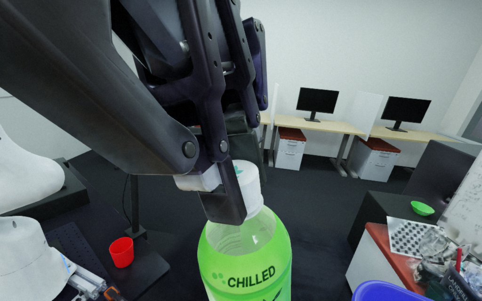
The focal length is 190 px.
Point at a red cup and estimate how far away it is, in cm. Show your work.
Pixel: (119, 254)
Endpoints: (118, 239), (128, 264)
Apparent size = sqrt((128 - 118)^2 + (264 - 239)^2) = 27 px
Real size ≈ 10.0 cm
Distance = focal length * real size / apparent size = 190 * 10.0 / 27 = 70.4 cm
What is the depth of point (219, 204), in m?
0.09
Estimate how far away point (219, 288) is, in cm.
10.7
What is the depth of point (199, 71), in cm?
6.4
